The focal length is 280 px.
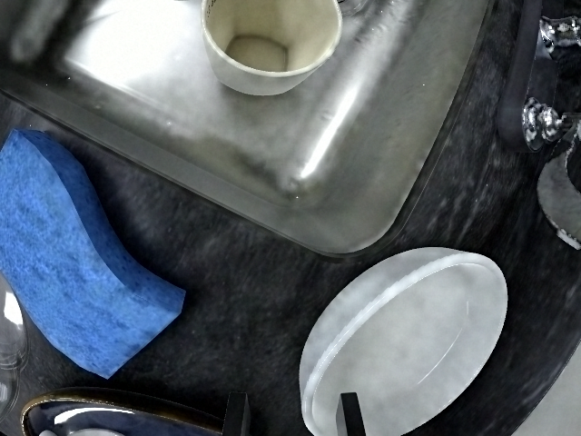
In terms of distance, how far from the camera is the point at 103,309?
103 mm

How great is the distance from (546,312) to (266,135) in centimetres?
28.9

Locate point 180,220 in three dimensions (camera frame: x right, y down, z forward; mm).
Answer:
(-53, 1, 127)

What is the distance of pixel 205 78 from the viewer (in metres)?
0.241

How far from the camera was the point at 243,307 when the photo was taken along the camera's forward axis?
14.6 centimetres

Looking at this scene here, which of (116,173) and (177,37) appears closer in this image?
(116,173)

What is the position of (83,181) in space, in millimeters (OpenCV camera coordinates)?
(-95, -17, 103)

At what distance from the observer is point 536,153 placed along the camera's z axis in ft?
0.585

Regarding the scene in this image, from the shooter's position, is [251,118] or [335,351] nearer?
[335,351]

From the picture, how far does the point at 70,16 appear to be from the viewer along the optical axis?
180 mm

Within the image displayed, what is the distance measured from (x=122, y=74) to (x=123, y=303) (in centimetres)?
23.3

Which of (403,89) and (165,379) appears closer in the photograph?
(165,379)

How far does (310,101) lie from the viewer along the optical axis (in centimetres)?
26.8

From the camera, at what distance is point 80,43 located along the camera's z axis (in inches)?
7.62

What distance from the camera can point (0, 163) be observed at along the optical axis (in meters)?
0.075

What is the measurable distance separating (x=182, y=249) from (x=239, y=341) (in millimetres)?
64

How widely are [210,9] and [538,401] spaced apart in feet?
1.145
